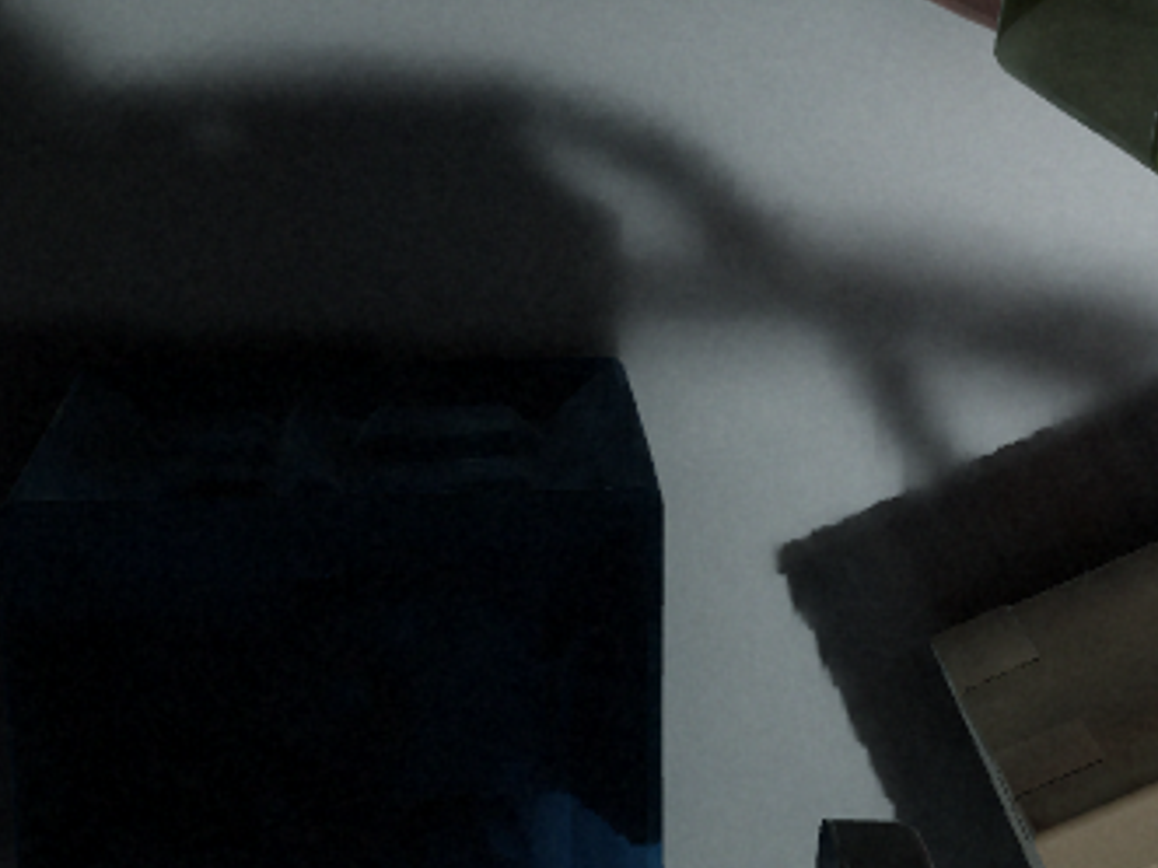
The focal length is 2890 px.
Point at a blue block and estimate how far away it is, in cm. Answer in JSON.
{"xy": [288, 761], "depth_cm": 23.7}
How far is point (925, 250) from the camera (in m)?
0.279
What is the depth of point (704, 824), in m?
0.294
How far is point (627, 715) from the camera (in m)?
0.234
